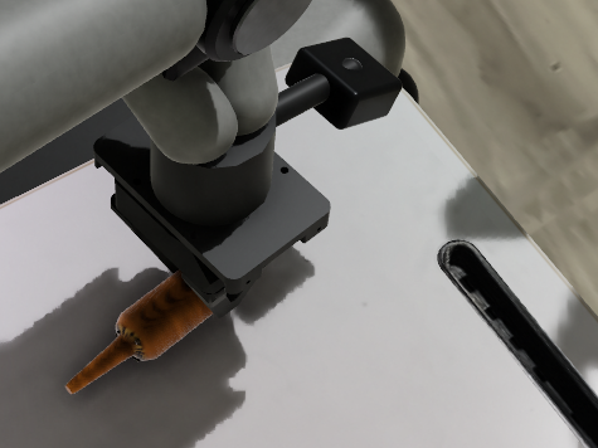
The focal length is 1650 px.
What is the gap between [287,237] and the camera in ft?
2.49

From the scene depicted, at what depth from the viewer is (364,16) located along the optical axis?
3.499ft

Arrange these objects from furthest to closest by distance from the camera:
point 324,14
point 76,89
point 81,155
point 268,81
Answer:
1. point 324,14
2. point 81,155
3. point 268,81
4. point 76,89

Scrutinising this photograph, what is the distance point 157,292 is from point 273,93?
15.3cm

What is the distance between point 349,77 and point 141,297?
157mm

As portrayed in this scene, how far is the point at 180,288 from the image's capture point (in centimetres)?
83.4

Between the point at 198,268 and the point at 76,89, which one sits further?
the point at 198,268

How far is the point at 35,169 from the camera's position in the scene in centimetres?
98.2

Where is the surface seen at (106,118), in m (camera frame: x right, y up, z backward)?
(-0.117, 0.064, -1.003)

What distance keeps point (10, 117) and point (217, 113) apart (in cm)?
16.2

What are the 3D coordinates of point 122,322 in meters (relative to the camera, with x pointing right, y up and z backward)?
(-0.088, -0.050, -0.827)

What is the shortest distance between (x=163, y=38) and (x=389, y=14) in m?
0.49

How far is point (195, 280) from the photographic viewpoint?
77.1 centimetres

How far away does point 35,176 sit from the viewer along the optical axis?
38.53 inches

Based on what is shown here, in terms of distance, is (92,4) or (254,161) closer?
(92,4)

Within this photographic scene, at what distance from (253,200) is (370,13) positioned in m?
0.34

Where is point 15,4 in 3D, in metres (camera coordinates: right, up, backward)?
(-0.098, 0.076, -0.572)

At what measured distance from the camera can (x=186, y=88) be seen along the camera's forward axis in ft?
2.30

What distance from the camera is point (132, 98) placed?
698 millimetres

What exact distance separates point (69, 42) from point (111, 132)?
0.21 meters

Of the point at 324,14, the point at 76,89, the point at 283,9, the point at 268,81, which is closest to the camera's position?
the point at 76,89

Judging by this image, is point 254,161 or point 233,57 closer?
point 233,57

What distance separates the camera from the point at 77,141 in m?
0.99
